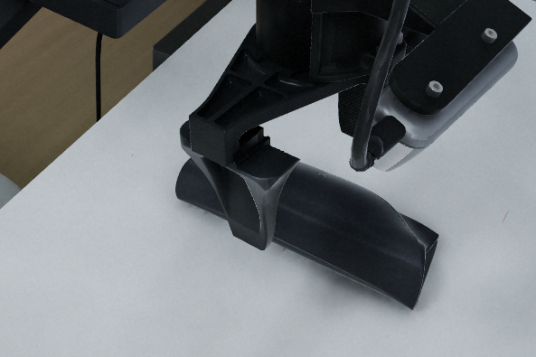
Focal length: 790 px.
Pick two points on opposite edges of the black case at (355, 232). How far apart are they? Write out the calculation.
Physical span ~ 6.1 cm
Edges: (336, 272), (375, 193)
Apparent span = sqrt((375 - 336)**2 + (272 - 193)**2) = 88 px
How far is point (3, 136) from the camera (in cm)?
169.5
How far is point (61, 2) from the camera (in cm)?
62.6
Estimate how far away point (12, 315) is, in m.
0.49
